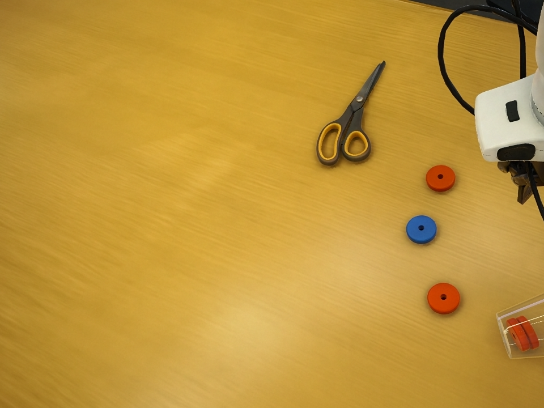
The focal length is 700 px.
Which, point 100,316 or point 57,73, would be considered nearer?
point 100,316

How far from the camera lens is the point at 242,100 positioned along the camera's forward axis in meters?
1.069

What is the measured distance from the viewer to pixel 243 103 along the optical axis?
1.064 meters

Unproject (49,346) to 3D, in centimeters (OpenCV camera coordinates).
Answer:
(-28.9, 18.6, 92.1)

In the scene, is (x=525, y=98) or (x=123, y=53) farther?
(x=123, y=53)

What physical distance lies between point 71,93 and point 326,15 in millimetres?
438

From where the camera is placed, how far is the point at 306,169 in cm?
97.4

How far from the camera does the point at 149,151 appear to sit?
3.470 feet

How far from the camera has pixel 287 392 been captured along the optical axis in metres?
0.813

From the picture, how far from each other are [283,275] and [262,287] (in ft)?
0.100

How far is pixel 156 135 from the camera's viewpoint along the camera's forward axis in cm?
107.2

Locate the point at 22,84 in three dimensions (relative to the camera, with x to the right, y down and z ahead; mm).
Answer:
(-423, -203, 1203)

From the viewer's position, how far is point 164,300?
0.917 metres

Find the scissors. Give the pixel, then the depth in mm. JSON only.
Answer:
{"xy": [359, 100], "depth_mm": 1004}

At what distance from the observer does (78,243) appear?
99.8cm

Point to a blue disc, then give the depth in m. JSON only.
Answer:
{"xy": [429, 233], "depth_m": 0.867}

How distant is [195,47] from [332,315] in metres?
0.537

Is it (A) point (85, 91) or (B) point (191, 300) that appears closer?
(B) point (191, 300)

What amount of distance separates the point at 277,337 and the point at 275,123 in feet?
1.090
